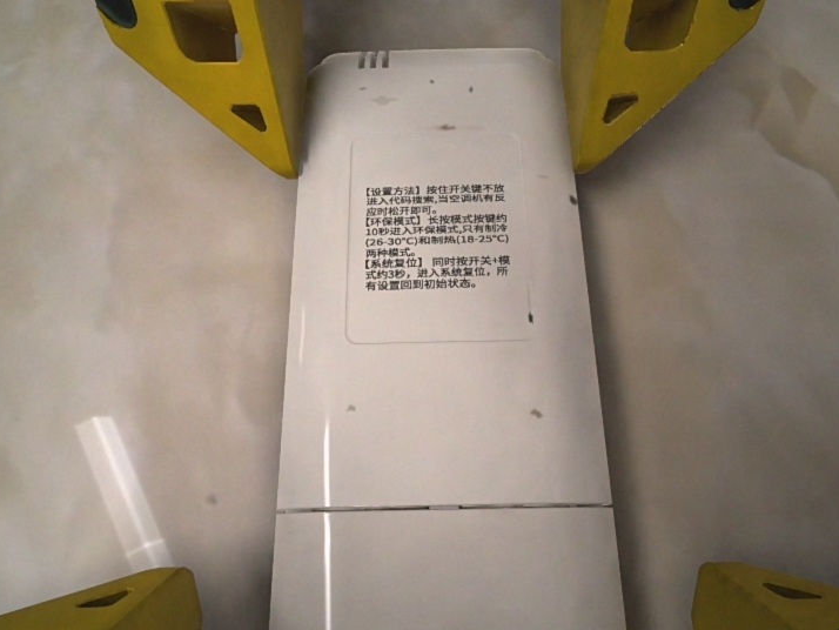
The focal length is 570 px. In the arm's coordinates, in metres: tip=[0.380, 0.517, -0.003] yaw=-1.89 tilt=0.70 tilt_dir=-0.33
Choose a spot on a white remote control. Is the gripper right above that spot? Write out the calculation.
White remote control: at (489, 379)
Spot straight below the gripper: (444, 592)
Offset right in the picture ≈ 0.007 m
Offset up in the picture ≈ 0.032 m
Picture right, in the arm's axes = (cos(yaw), sin(yaw)) = (cos(-1.89), sin(-1.89)) = (-0.314, -0.949)
Picture up, in the arm's axes = (-sin(yaw), cos(yaw)) = (0.949, -0.314)
Move = offset right · picture right + offset up · picture up = 0.007 · (-0.314, -0.949) + 0.032 · (0.949, -0.314) = (0.028, -0.017) m
New position = tip + move = (0.380, 0.517) + (0.028, -0.017) = (0.408, 0.500) m
Length of the move = √(0.028² + (-0.017)²) = 0.033 m
Lined up (within 0.02 m)? 0.033 ≥ 0.02, so no
